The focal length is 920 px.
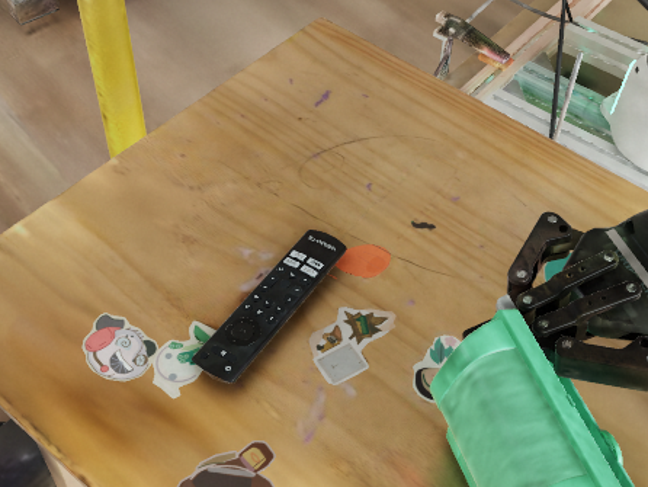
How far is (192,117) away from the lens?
854 mm

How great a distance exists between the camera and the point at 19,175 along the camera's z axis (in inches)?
83.15

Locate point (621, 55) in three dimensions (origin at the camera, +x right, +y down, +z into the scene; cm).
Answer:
(39.3, -24.8, 121.7)

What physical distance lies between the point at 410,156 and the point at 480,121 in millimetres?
83

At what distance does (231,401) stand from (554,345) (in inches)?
9.38

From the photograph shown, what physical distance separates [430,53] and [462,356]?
2017mm

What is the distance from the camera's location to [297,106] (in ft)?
2.843

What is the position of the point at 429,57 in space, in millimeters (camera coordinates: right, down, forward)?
(279, -492, 2437)

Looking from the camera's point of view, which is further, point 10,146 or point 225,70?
point 225,70

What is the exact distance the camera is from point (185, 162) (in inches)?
32.12

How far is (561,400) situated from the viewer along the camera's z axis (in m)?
0.501

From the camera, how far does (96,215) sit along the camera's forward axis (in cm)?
77.2

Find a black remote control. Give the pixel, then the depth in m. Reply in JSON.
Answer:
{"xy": [262, 314], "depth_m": 0.689}

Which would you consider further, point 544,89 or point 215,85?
point 215,85

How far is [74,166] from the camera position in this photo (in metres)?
2.135

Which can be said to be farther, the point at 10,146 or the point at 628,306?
the point at 10,146

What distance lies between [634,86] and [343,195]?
0.452 metres

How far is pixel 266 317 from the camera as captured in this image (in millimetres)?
688
